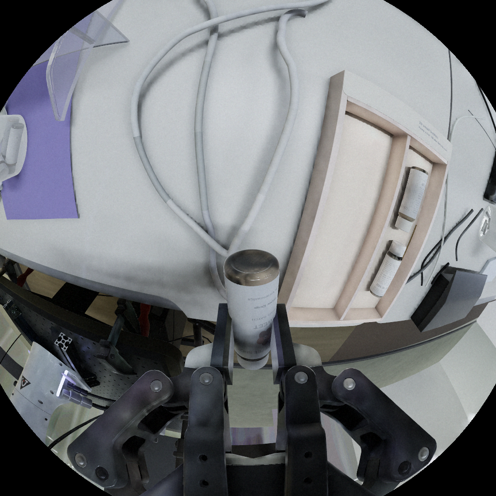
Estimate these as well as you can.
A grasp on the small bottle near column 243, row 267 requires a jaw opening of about 0.022 m.
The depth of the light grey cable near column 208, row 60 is 0.112 m.
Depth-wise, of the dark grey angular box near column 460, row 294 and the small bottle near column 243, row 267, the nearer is the small bottle.
